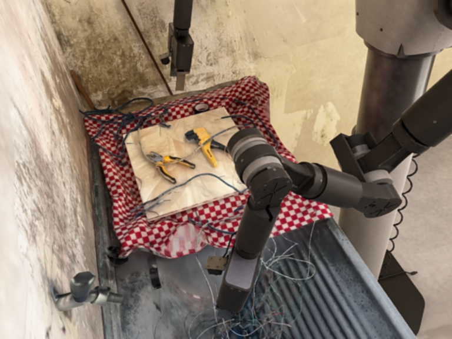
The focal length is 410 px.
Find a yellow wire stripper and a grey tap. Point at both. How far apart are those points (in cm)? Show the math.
Yellow wire stripper: at (198, 137), depth ≈ 117.0 cm
Grey tap: at (67, 302), depth ≈ 54.6 cm
Gap in the image plane ≈ 30.0 cm
Depth gap = 117.0 - 54.6 = 62.4 cm
Straight-line distance = sqrt(gap in the image plane^2 + depth gap^2) = sqrt(30.0^2 + 62.4^2) = 69.2 cm
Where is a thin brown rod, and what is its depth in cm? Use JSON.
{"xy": [154, 61], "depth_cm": 143.6}
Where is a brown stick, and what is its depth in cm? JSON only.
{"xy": [80, 86], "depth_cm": 141.6}
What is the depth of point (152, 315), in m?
0.864
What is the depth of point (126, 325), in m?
0.806
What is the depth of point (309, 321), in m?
0.848
